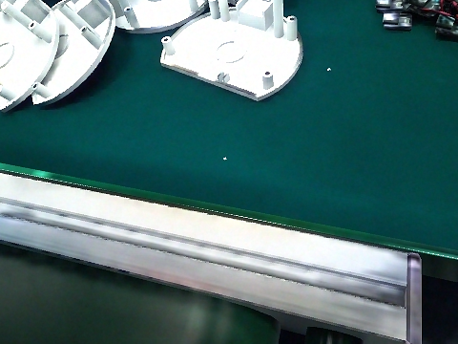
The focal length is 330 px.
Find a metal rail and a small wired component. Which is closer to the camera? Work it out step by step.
Metal rail: at (178, 242), depth ≈ 14.8 cm
Small wired component: at (393, 18), depth ≈ 19.3 cm
Depths: 14.8 < 19.3
Closer to the camera: metal rail
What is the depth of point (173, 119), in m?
0.179
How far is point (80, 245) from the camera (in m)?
0.148
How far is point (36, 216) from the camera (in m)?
0.163
